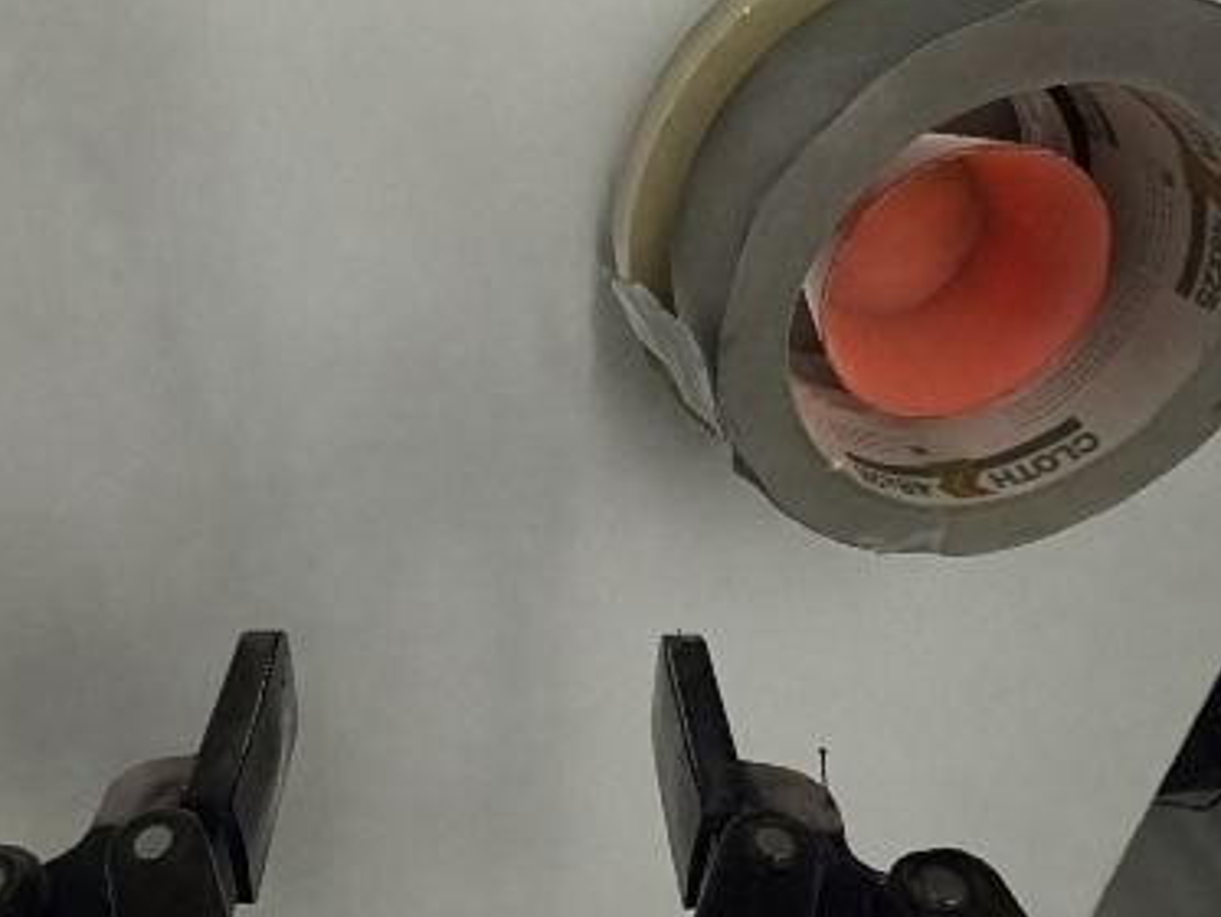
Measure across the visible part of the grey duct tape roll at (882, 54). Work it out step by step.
Actual size ~ 11.0 cm
Edges: (782, 34), (1198, 450)
Apparent size = sqrt((1198 - 782)**2 + (450 - 34)**2) = 588 px
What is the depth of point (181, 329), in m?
0.242
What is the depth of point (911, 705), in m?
0.323
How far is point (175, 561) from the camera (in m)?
0.284
